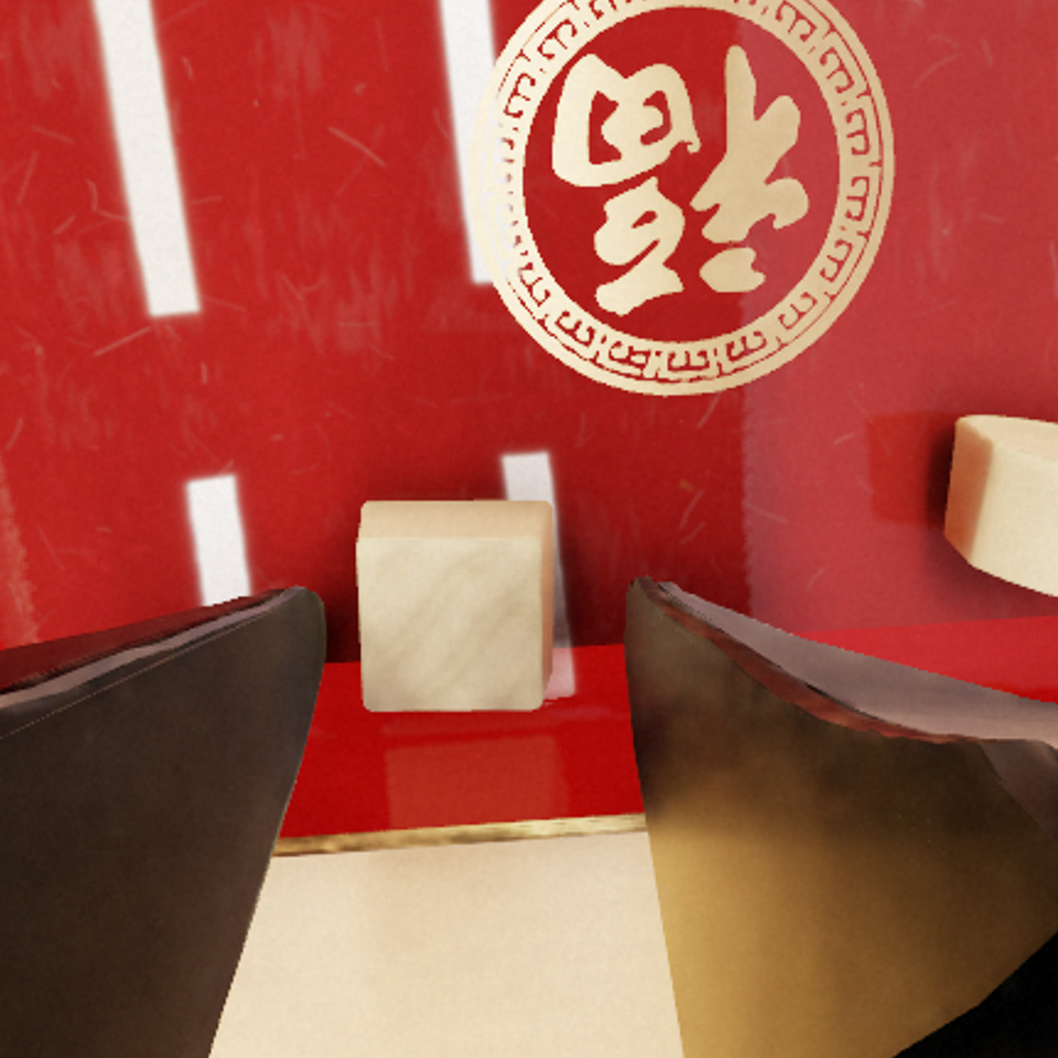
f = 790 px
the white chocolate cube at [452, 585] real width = 1.0 in
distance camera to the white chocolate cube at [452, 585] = 3.8 in
